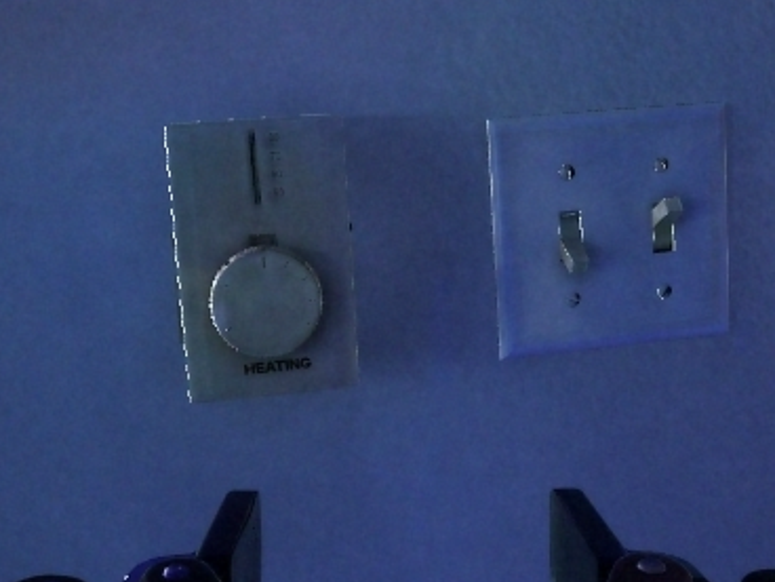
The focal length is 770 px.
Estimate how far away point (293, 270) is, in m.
0.302
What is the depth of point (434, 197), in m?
0.355
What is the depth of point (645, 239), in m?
0.364
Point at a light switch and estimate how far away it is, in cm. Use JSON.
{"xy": [584, 315], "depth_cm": 36.4}
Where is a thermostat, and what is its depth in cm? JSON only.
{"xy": [297, 207], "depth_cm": 30.6}
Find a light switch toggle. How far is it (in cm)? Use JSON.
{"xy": [573, 241], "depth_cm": 35.8}
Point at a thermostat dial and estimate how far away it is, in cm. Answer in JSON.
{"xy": [274, 313], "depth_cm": 30.3}
